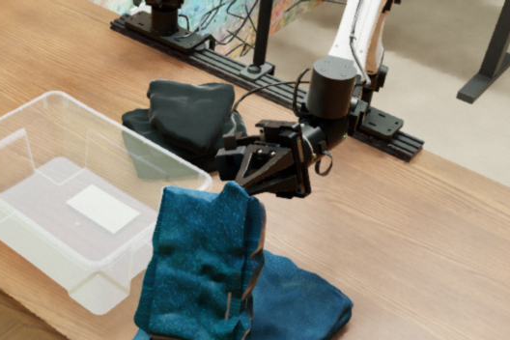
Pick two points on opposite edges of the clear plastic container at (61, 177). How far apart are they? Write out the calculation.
True size ≈ 28.4 cm
Opposite edges: (14, 250), (111, 119)
Size in pixels = √((111 − 14)² + (250 − 119)²) = 163 px
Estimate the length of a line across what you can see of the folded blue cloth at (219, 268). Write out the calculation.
True size ≈ 15.1 cm
Opposite edges: (151, 254), (258, 276)
Size in pixels = √((258 − 151)² + (276 − 254)²) = 109 px
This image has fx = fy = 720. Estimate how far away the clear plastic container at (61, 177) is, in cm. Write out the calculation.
Depth = focal length × true size ÷ size in pixels = 720 × 28.4 ÷ 163 = 125.4 cm
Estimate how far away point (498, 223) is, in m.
1.284
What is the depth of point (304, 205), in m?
1.309
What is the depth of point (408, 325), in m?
1.111
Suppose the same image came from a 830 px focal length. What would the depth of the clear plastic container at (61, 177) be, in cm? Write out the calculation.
Depth = focal length × true size ÷ size in pixels = 830 × 28.4 ÷ 163 = 144.6 cm
